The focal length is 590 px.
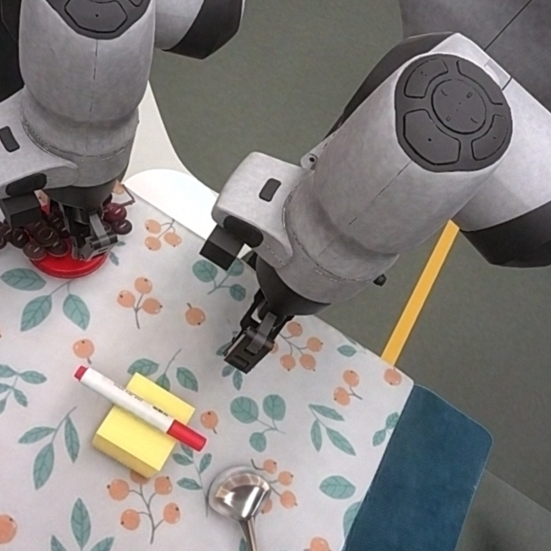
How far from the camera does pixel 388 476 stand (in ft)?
2.33

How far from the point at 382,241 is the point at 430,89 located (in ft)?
0.29

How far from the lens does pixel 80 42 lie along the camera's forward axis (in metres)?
0.36

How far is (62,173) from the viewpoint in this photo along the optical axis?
463 mm

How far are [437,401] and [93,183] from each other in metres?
0.53

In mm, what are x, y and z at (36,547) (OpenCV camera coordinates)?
(-229, 260, 552)

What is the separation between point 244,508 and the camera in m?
0.59

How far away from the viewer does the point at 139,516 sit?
1.951 feet

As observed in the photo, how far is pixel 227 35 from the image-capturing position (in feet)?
1.58

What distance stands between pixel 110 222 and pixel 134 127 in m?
0.22

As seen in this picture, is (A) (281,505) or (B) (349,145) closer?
(B) (349,145)

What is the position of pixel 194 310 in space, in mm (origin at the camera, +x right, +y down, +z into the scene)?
(-98, 42, 707)

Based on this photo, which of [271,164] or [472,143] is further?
[271,164]

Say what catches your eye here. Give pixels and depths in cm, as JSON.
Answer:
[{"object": "silver ladle", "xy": [237, 483], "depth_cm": 61.0}, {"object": "red capped marker", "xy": [99, 386], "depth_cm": 55.0}]

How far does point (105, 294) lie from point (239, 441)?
23.0cm

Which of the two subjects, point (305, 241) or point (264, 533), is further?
point (264, 533)

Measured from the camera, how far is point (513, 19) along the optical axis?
0.52 meters

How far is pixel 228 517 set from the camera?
0.60m
